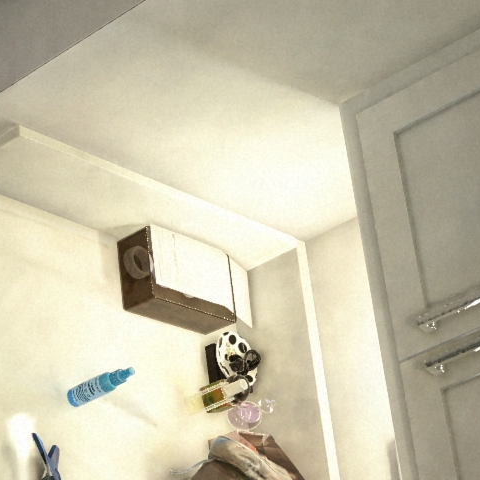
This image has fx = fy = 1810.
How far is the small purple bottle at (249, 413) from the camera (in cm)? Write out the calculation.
Actual span ~ 8.4 cm
Opposite edges: (230, 424), (274, 401)
Span in pixels = sqrt((274 - 230)**2 + (424 - 401)**2) = 50 px
Distance from the camera = focal length * actual span / span in pixels = 1810 * 8.4 / 50 = 304.1 cm
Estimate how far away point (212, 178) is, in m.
2.846
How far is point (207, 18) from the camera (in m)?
2.439
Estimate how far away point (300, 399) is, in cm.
296.0
